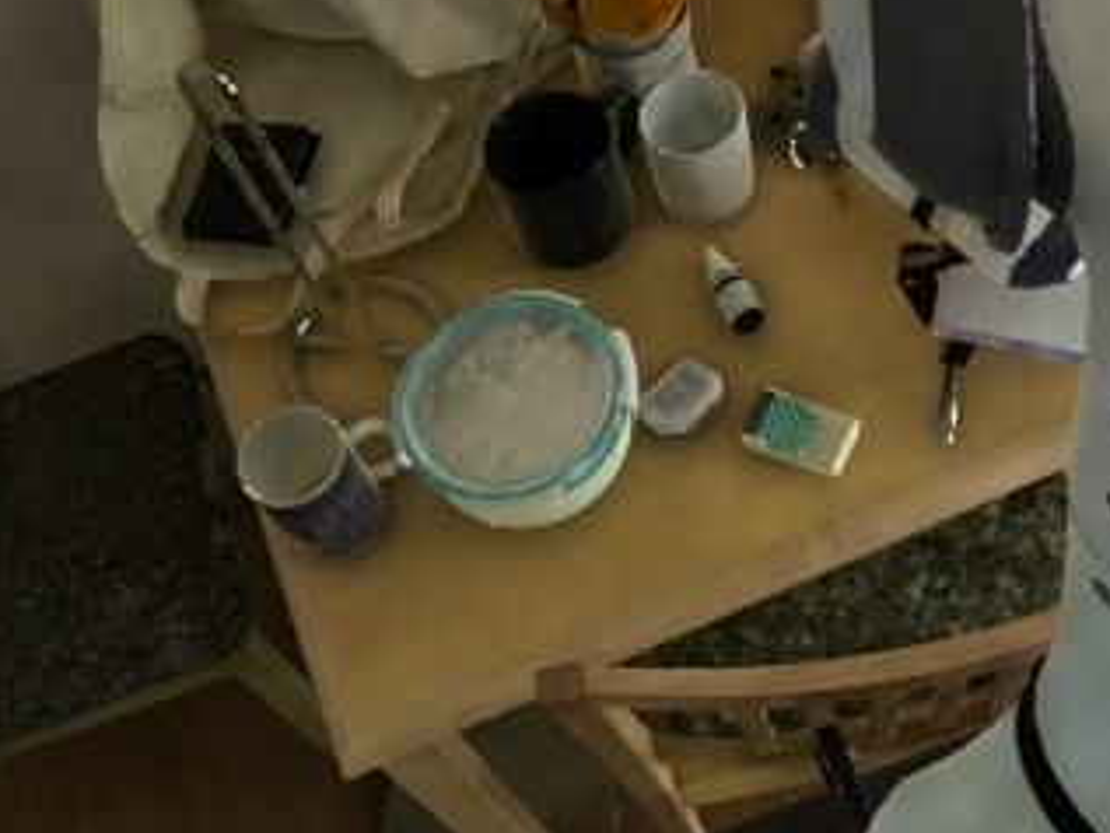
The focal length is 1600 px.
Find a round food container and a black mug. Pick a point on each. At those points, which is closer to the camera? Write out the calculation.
Round food container: pixel (512, 397), depth ~ 109.6 cm
Black mug: pixel (544, 159), depth ~ 122.7 cm
Compare the depths: 109.6 < 122.7
Answer: round food container
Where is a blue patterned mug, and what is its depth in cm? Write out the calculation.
Location: (288, 456)
Edge pixels: (238, 466), (381, 494)
Size in pixels = sqrt((381 - 238)**2 + (494 - 466)**2) = 146 px
Actual size ~ 10.1 cm
Depth = focal length * actual size / size in pixels = 1600 * 10.1 / 146 = 110.7 cm
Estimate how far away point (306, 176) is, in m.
1.277
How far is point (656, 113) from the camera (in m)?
1.179
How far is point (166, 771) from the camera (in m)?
1.993
